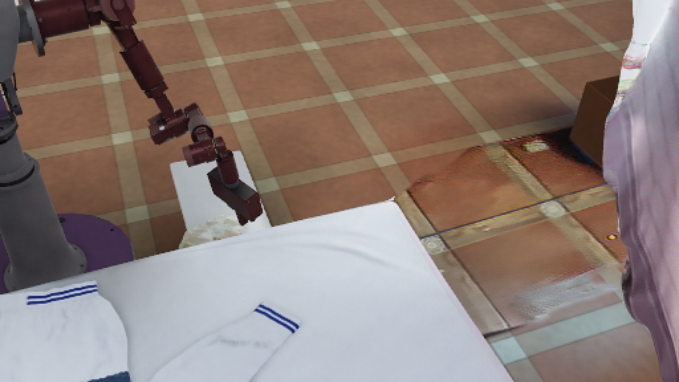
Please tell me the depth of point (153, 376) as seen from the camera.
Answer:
Approximately 1.45 m.
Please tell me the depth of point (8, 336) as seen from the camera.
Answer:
Approximately 1.51 m.
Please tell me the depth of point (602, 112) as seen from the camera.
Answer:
Approximately 3.15 m.
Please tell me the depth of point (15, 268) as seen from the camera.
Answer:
Approximately 2.12 m.
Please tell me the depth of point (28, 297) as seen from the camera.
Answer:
Approximately 1.59 m.
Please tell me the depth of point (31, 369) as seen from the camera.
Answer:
Approximately 1.45 m.
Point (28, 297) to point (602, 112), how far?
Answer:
Approximately 2.56 m.
